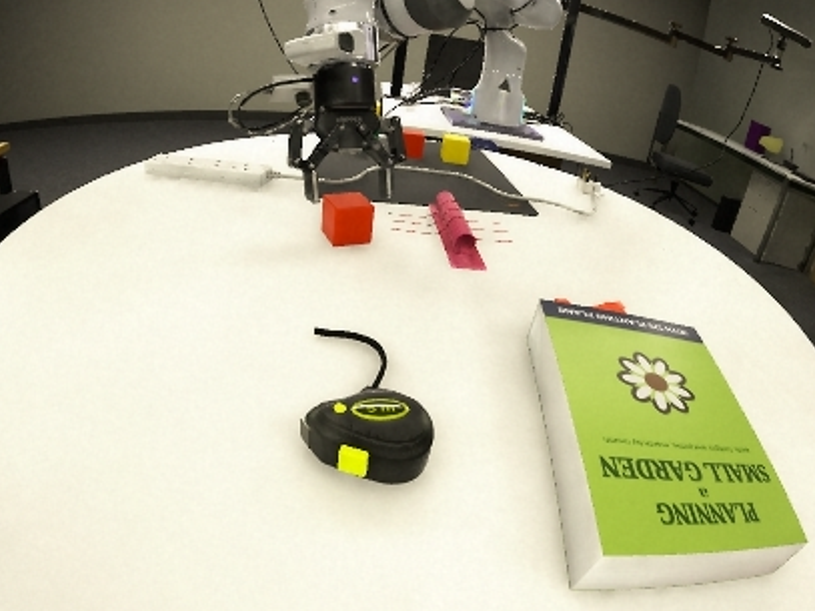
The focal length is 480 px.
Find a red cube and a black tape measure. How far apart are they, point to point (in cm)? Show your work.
Red cube: at (355, 229), depth: about 56.2 cm
Black tape measure: at (349, 425), depth: about 28.7 cm
Offset across the image: about 16.6 cm
Depth offset = 56.2 - 28.7 = 27.5 cm
Total distance = sqrt(offset across the image^2 + depth offset^2) = sqrt(16.6^2 + 27.5^2) = 32.1 cm
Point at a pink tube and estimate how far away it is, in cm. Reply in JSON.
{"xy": [445, 207], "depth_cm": 64.7}
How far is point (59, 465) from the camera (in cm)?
26.5
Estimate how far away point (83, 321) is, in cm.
39.7
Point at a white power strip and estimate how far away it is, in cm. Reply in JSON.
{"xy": [189, 163], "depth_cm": 73.6}
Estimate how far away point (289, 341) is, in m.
0.409
